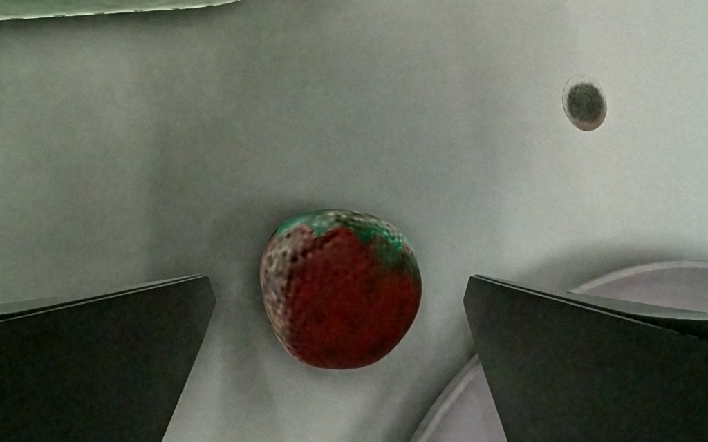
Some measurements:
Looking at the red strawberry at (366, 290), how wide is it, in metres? 0.045
